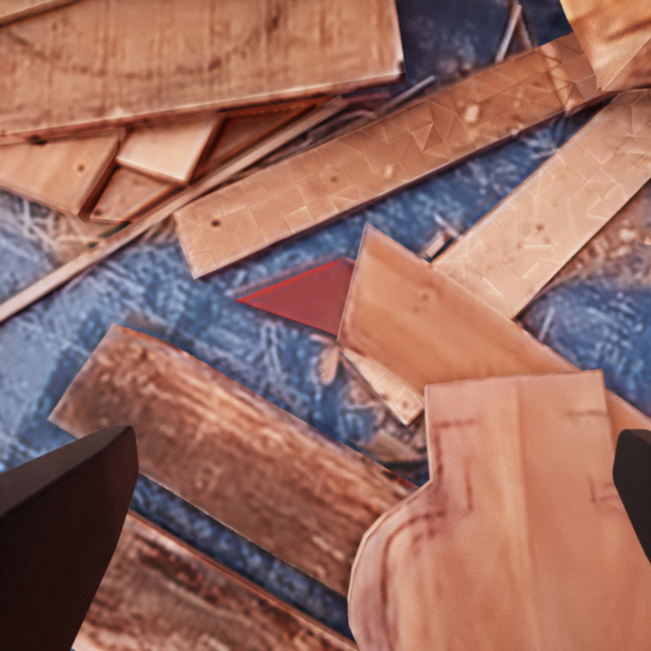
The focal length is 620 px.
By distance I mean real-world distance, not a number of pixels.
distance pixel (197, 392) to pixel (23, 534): 185 mm
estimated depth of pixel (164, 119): 267 mm
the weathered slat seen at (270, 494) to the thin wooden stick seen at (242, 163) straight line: 149 mm
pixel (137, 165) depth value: 277 mm
